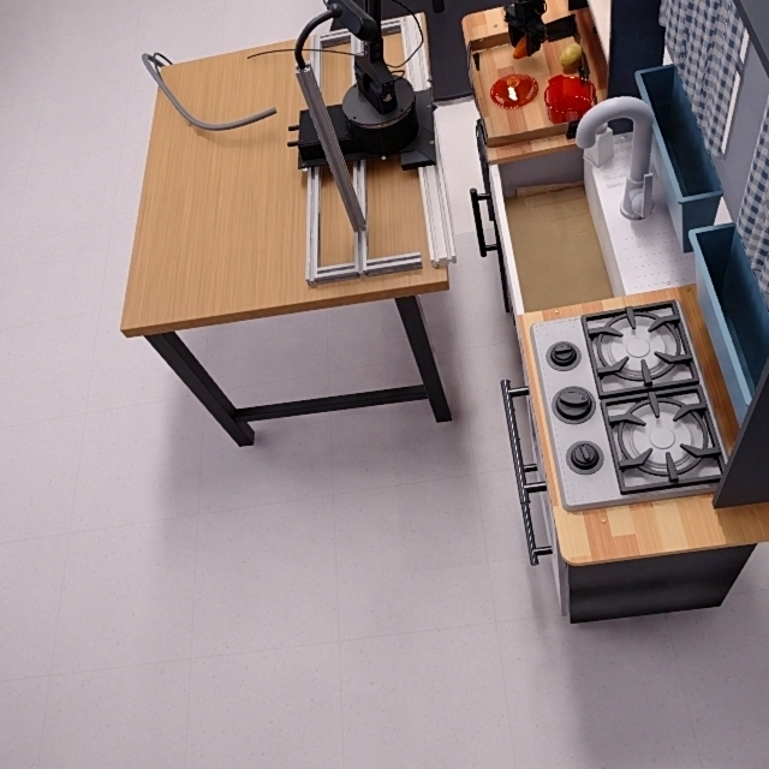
I'm about to grab the clear orange pot lid. How wide is it?
A) 0.5 feet
B) 0.3 feet
C) 0.9 feet
D) 1.6 feet
Answer: B
Quick one: depth of the oven door seen at (559, 568)?
A) 7.1 feet
B) 4.0 feet
Answer: B
When you look at this photo, can you tell me which of the two, the tap spout or the clear red pot seen at (562, 103), is positioned farther away from the camera that took it?
A) the clear red pot
B) the tap spout
Answer: A
the knob seen at (580, 406) broader than 0.4 feet
A) Yes
B) No
Answer: B
